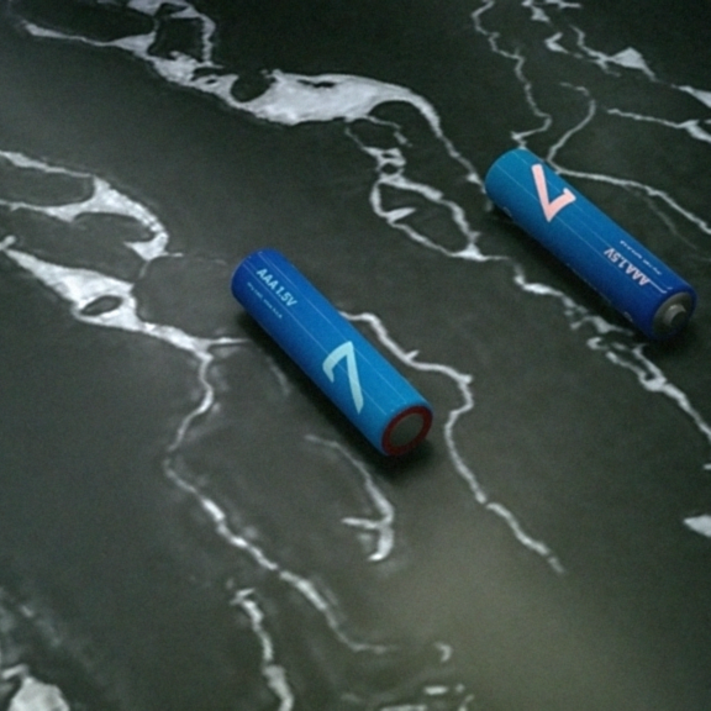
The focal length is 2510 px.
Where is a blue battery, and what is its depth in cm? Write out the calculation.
Pixel: (620, 277)
Edge pixels: (569, 267), (610, 219)
Size in the image = √((610 - 569)² + (267 - 219)²) = 63 px
True size ≈ 1.0 cm
Distance = focal length · true size / size in the image = 2510 · 1.0 / 63 = 39.8 cm
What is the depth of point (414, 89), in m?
0.446
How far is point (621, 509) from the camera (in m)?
0.370
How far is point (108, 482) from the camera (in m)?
0.379
